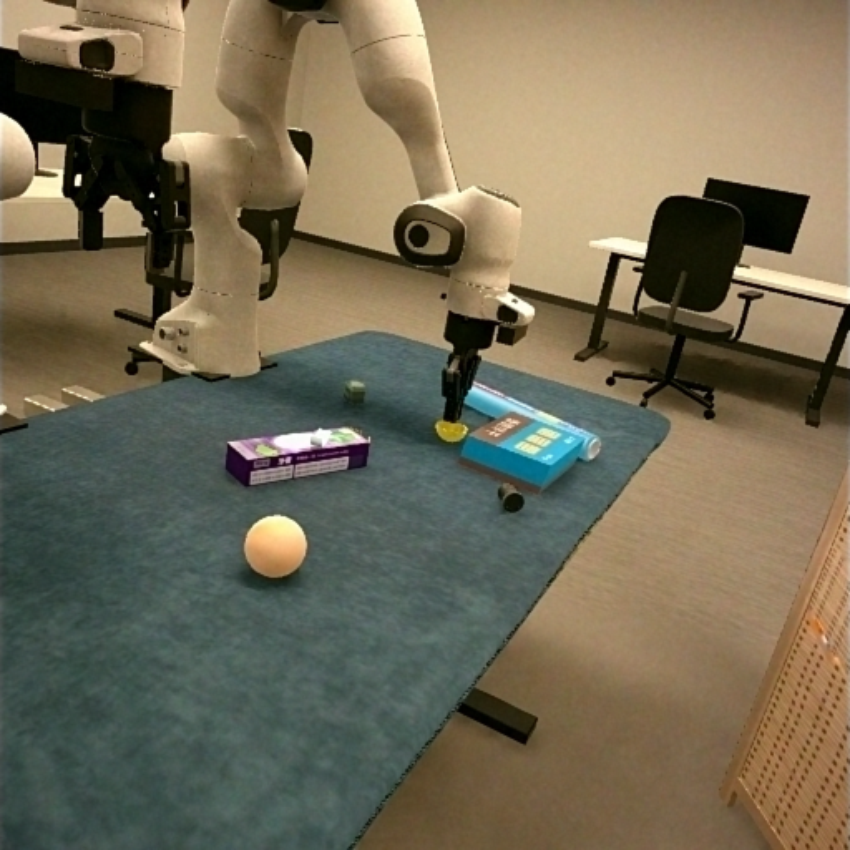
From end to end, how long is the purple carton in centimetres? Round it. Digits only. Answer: 19
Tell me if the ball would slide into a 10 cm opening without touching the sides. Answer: Yes.
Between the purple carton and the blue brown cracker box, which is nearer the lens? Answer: purple carton
